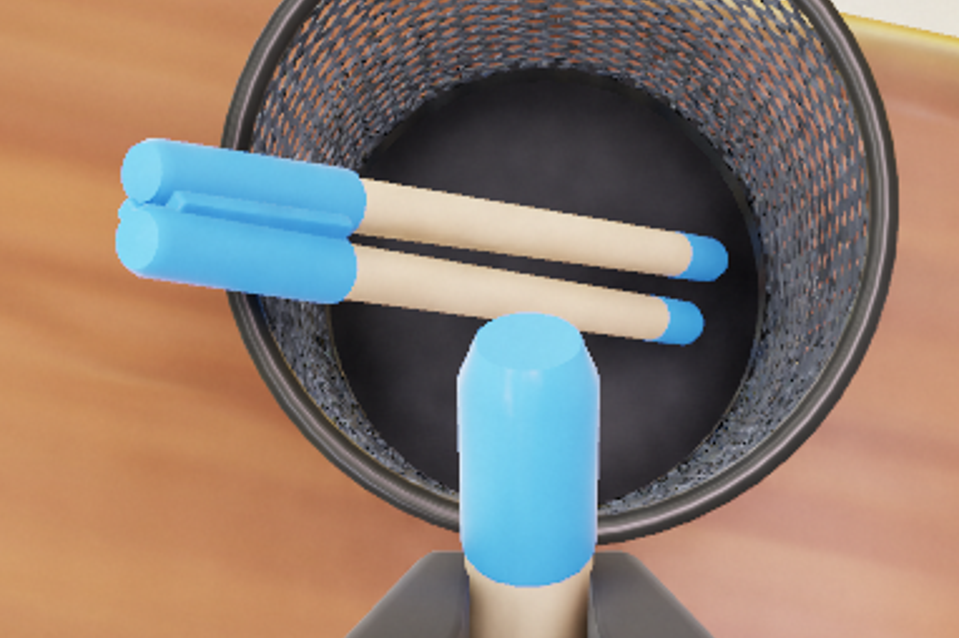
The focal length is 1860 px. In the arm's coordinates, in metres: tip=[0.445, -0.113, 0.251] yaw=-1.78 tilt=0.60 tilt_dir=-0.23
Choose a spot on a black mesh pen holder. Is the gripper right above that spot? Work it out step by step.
Black mesh pen holder: pixel (638, 144)
Spot straight below the gripper: (515, 573)
Offset right in the image ~ 0.023 m
Offset up in the image ~ 0.080 m
Image right, in the arm's axes = (cos(yaw), sin(yaw)) = (cos(-1.78), sin(-1.78)) = (-0.208, -0.978)
Image up, in the arm's axes = (-sin(yaw), cos(yaw)) = (0.978, -0.208)
Move = offset right * image right + offset up * image up = 0.023 * (-0.208, -0.978) + 0.080 * (0.978, -0.208) = (0.073, -0.039) m
Target = tip + move = (0.445, -0.113) + (0.073, -0.039) = (0.518, -0.152) m
Distance to move = sqrt(0.073**2 + (-0.039)**2) = 0.083 m
Lined up (within 0.02 m)? 0.083 >= 0.02, so no
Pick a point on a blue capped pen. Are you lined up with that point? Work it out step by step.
Blue capped pen: pixel (234, 254)
Spot straight below the gripper: (515, 573)
Offset right in the image ~ -0.036 m
Offset up in the image ~ 0.043 m
Image right, in the arm's axes = (cos(yaw), sin(yaw)) = (cos(-1.78), sin(-1.78)) = (-0.208, -0.978)
Image up, in the arm's axes = (-sin(yaw), cos(yaw)) = (0.978, -0.208)
Move = offset right * image right + offset up * image up = -0.036 * (-0.208, -0.978) + 0.043 * (0.978, -0.208) = (0.050, 0.026) m
Target = tip + move = (0.445, -0.113) + (0.050, 0.026) = (0.495, -0.087) m
Distance to move = sqrt(0.050**2 + 0.026**2) = 0.056 m
Lined up (within 0.02 m)? 0.056 >= 0.02, so no
